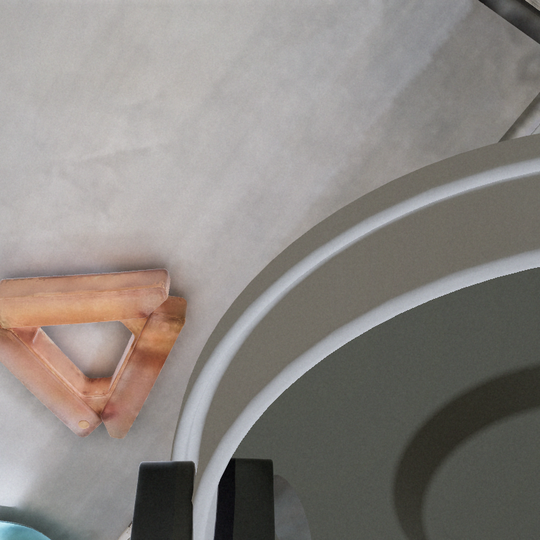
Prompt: Which way should the end effector shift to line up with the orange triangle at pixel (143, 299), left or right? Reply in plain English.
Response: Left for the orange triangle at pixel (143, 299).

Prompt: If the gripper moves 130 millimeters in the direction it points, is it still short of the orange triangle at pixel (143, 299), or not? (yes/no)
Response: yes

